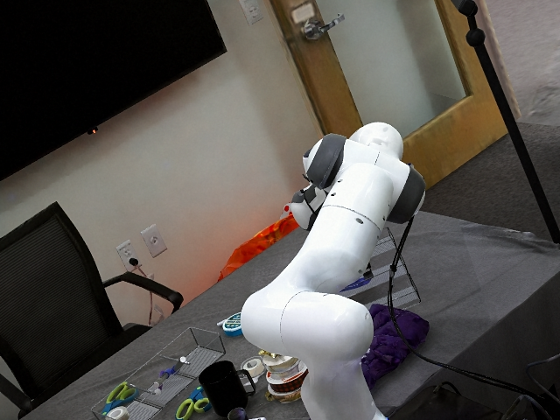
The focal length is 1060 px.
the spot at pixel (528,276) observed depth (feet) ... 7.7
the ribbon spool located at (297,394) observed depth (feet) ... 7.4
the black mug located at (224,396) observed depth (feet) ... 7.4
the white spool located at (281,375) observed depth (feet) ... 7.5
the spot at pixel (273,123) observed depth (feet) ... 14.3
the spot at pixel (195,108) observed depth (feet) ... 13.6
depth of the spot at pixel (42,106) (feet) ... 12.1
depth reading for the spot at pixel (18,210) (feet) ... 12.5
